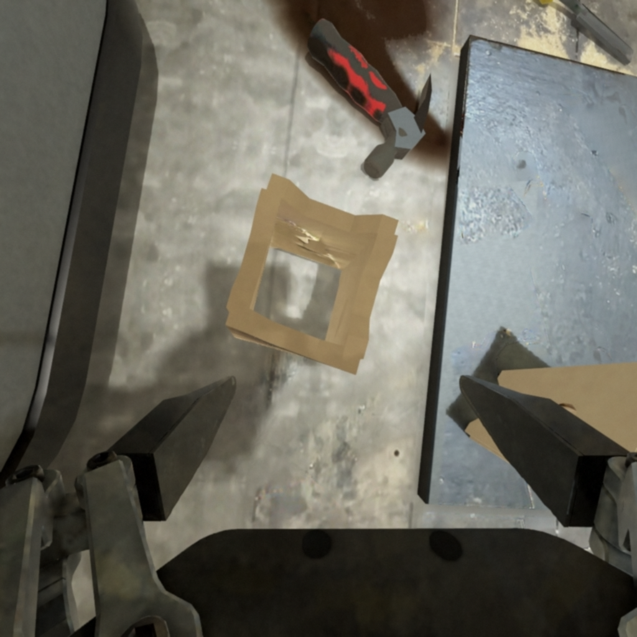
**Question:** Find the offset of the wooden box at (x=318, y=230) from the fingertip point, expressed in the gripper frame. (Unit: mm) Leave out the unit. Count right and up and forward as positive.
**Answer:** -15, +70, +67

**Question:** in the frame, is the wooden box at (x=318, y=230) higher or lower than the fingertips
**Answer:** higher

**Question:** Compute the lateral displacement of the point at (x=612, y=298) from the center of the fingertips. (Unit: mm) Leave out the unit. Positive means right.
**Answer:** +332

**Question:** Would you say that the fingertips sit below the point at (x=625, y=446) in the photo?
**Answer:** no

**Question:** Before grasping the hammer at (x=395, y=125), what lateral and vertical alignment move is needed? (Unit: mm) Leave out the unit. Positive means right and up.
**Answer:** +64, +193

